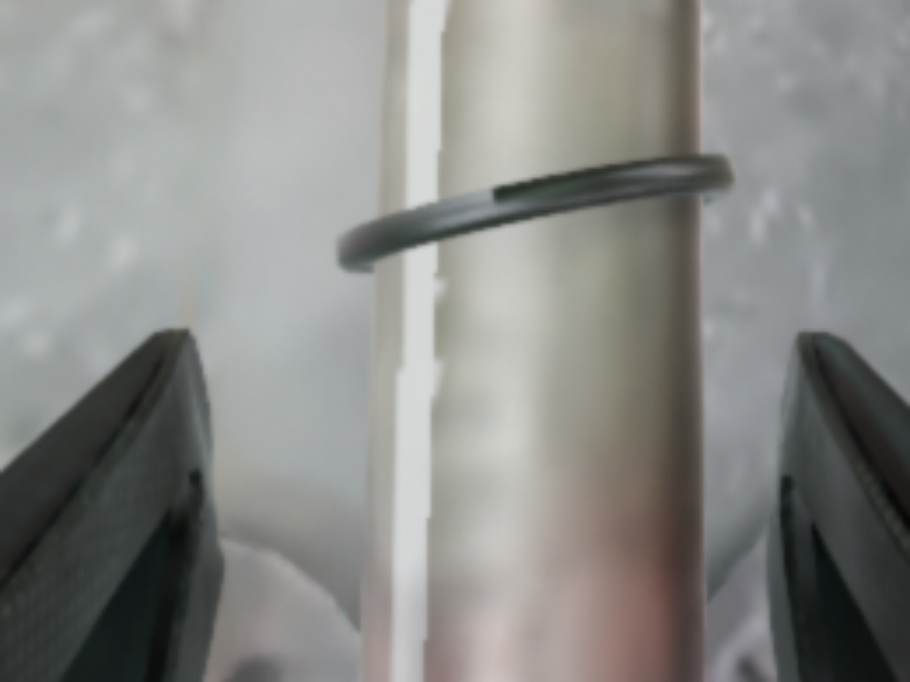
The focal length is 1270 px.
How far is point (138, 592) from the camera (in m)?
0.102
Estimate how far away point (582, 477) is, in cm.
8.7
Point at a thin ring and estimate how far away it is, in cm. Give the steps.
Position in the image: (414, 222)
Edges: (335, 248), (734, 169)
Apparent size = sqrt((734 - 335)^2 + (248 - 169)^2) = 407 px
Real size: about 3.1 cm
Depth = focal length * real size / apparent size = 1270 * 3.1 / 407 = 9.7 cm
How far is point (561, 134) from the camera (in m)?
0.090
